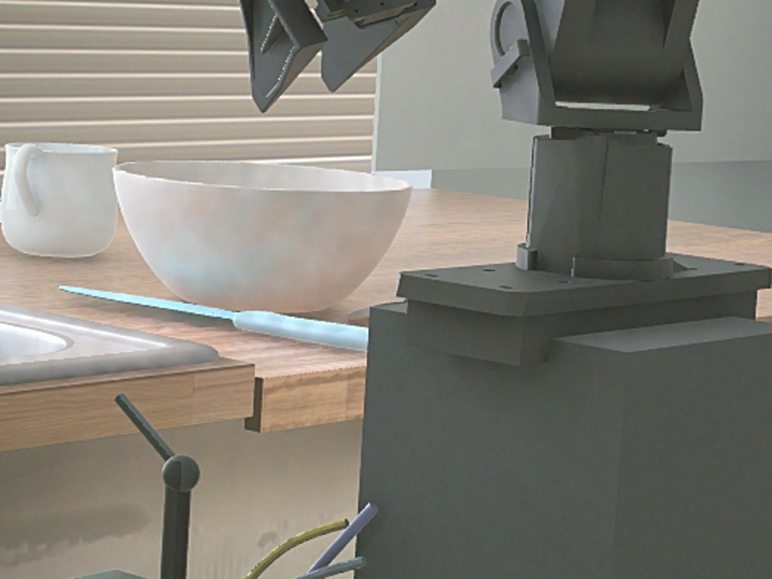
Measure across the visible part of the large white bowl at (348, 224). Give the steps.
True size ≈ 16.8 cm
Opposite edges: (128, 231), (391, 243)
Size in the image = sqrt((391 - 128)^2 + (243 - 231)^2) = 263 px
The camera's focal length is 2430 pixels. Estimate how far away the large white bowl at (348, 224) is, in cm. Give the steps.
Depth = focal length * true size / size in the image = 2430 * 16.8 / 263 = 155.2 cm
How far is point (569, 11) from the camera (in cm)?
104.5
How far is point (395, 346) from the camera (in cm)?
107.0
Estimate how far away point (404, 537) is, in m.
1.073
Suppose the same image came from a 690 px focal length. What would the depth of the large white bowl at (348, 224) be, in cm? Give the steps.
Depth = focal length * true size / size in the image = 690 * 16.8 / 263 = 44.1 cm
